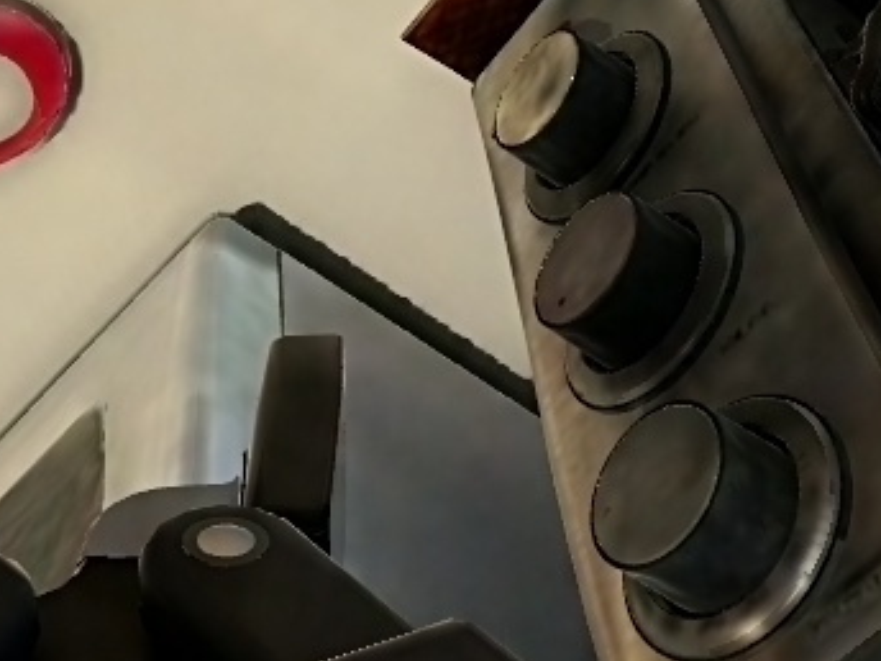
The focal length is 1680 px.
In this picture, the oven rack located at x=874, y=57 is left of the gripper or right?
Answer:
Right.
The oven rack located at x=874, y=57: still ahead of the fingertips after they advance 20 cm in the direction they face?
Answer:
No.
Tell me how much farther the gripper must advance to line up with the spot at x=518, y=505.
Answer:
24.9 cm.
